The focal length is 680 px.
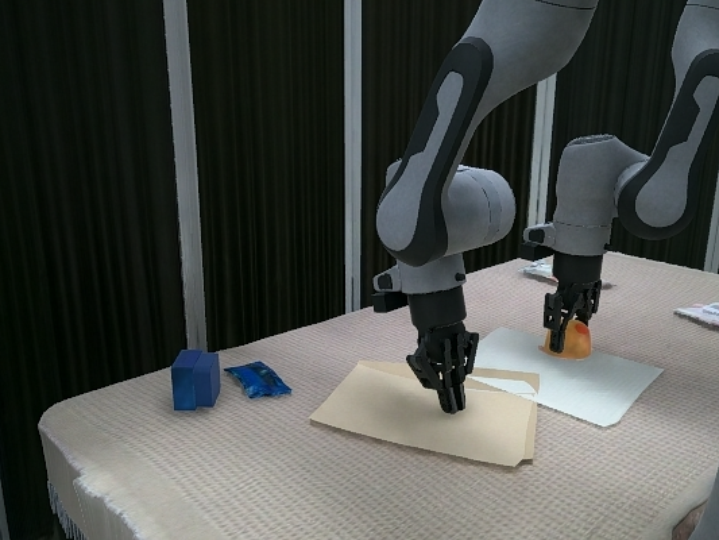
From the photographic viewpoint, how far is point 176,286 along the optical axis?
1.58m

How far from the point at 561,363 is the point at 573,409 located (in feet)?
0.51

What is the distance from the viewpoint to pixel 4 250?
124.1cm

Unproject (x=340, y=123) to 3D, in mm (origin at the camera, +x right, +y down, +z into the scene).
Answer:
(-52, -404, 1888)

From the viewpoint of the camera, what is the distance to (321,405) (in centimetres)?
95.8

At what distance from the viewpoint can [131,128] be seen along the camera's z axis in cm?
141.1

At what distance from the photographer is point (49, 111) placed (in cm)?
126.5

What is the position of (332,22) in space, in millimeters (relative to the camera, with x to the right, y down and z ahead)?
(-71, -648, 1791)

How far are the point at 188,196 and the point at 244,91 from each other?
0.29m

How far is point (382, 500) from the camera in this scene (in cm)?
75.9

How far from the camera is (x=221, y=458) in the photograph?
83.7cm

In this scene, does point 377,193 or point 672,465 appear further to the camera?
point 377,193

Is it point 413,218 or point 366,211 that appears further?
point 366,211

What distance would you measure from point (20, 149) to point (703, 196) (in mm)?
1854

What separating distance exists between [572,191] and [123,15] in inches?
36.76

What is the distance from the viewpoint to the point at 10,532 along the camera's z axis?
4.408 feet

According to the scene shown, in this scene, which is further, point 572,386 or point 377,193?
point 377,193
